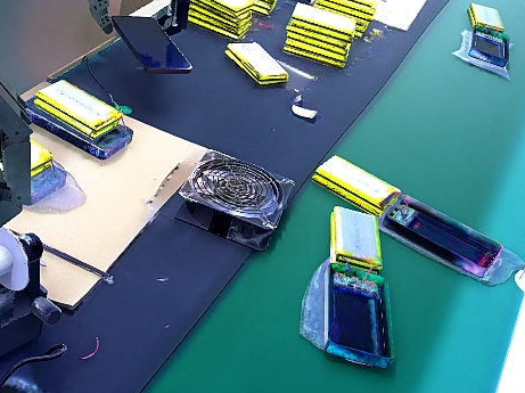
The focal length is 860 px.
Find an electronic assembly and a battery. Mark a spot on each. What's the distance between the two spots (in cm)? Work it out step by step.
Electronic assembly: at (491, 33), depth ~ 179.0 cm
Battery: at (59, 104), depth ~ 117.5 cm
Gap in the image plane ~ 86.7 cm
Depth gap = 179.0 - 117.5 = 61.5 cm
Distance = sqrt(gap in the image plane**2 + depth gap**2) = sqrt(86.7**2 + 61.5**2) = 106.3 cm
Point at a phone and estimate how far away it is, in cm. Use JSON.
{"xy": [149, 35], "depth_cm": 129.4}
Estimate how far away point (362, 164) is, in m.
1.306
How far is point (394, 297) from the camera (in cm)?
107.1
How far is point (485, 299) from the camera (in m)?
1.104
